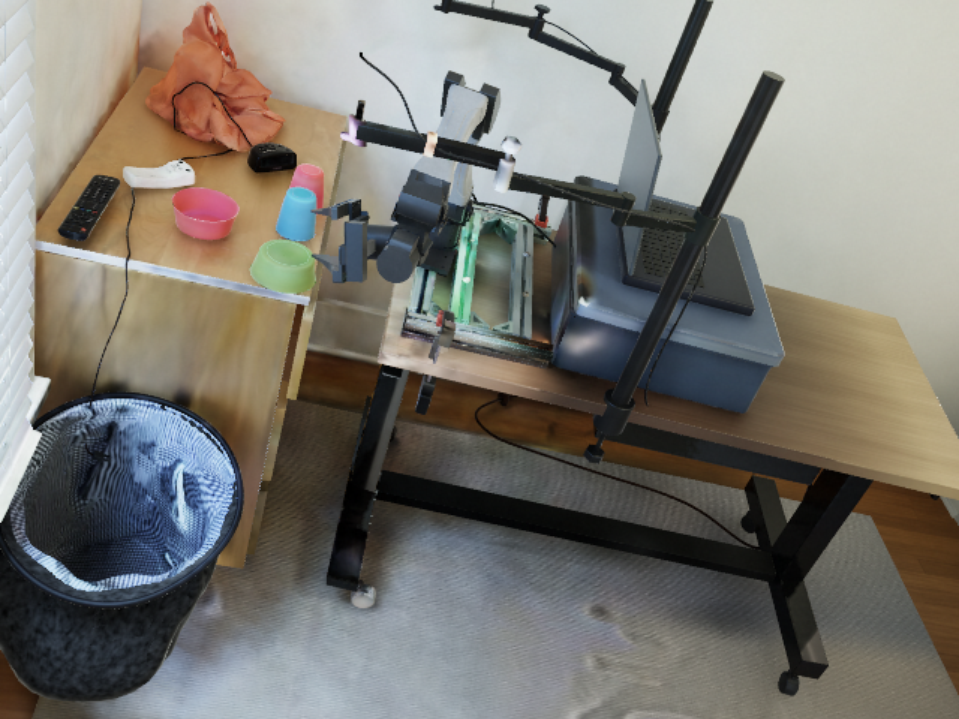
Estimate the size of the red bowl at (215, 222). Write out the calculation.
Actual size ≈ 12.1 cm
Edges: (175, 213), (238, 213)
Size in pixels = 238 - 175 = 63 px
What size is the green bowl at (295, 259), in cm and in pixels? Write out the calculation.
Actual size ≈ 11.4 cm
Edges: (250, 266), (314, 266)
Size in pixels = 314 - 250 = 64 px
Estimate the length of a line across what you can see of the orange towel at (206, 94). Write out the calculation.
Actual size ≈ 24.5 cm
Edges: (177, 51), (244, 151)
Size in pixels = √((244 - 177)² + (151 - 51)²) = 120 px
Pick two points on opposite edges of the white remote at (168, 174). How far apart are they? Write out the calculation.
Actual size ≈ 12.9 cm
Edges: (124, 180), (193, 171)
Size in pixels = √((193 - 124)² + (180 - 171)²) = 70 px
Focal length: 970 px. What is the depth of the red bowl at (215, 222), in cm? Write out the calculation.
Depth = focal length · actual size / size in pixels = 970 · 12.1 / 63 = 186.3 cm
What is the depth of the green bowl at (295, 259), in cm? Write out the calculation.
Depth = focal length · actual size / size in pixels = 970 · 11.4 / 64 = 172.8 cm
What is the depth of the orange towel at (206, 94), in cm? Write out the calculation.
Depth = focal length · actual size / size in pixels = 970 · 24.5 / 120 = 198.0 cm
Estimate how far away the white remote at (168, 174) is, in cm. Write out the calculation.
Depth = focal length · actual size / size in pixels = 970 · 12.9 / 70 = 178.8 cm
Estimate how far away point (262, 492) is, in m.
2.029
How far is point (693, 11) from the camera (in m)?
1.918
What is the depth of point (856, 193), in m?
2.597
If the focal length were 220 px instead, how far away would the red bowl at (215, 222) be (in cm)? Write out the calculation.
Depth = focal length · actual size / size in pixels = 220 · 12.1 / 63 = 42.3 cm
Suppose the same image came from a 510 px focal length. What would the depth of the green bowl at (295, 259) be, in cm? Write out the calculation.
Depth = focal length · actual size / size in pixels = 510 · 11.4 / 64 = 90.8 cm
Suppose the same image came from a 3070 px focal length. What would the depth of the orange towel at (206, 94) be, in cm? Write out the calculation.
Depth = focal length · actual size / size in pixels = 3070 · 24.5 / 120 = 626.8 cm
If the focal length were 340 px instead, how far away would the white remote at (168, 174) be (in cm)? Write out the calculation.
Depth = focal length · actual size / size in pixels = 340 · 12.9 / 70 = 62.7 cm
